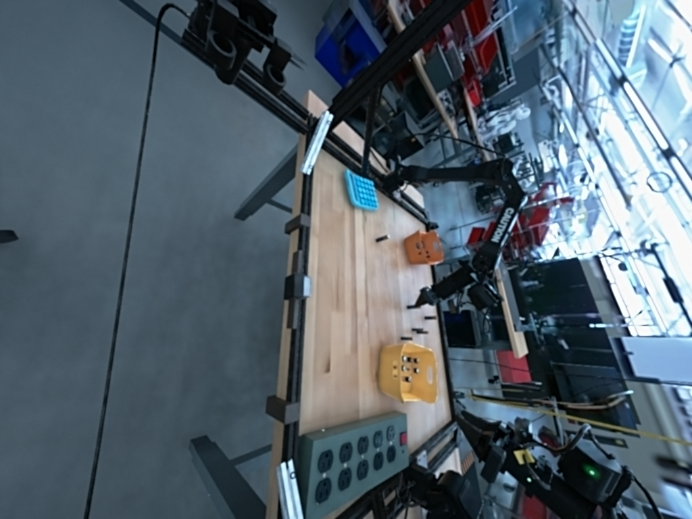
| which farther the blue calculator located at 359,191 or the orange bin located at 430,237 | orange bin |
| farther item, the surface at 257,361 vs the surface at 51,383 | surface at 257,361 |
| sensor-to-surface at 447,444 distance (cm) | 73.5 |
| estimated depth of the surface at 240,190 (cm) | 127.9 |
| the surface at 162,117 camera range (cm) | 107.0 |
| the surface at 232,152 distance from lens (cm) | 130.2 |
